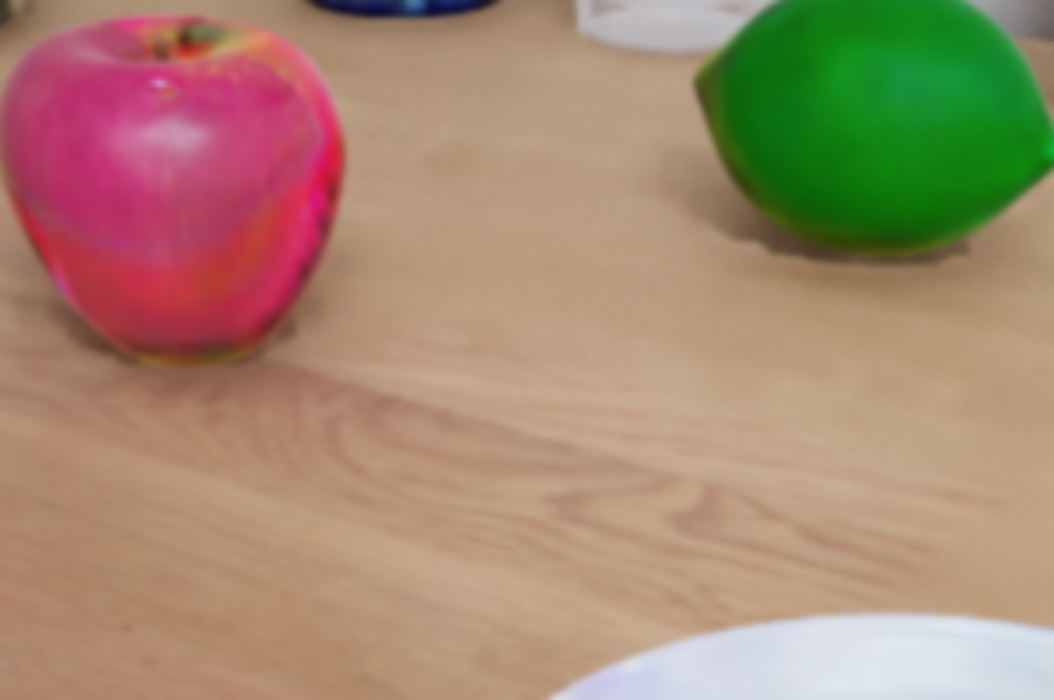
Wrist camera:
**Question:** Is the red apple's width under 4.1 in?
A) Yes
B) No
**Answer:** A

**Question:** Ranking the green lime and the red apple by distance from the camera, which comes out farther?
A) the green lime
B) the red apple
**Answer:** A

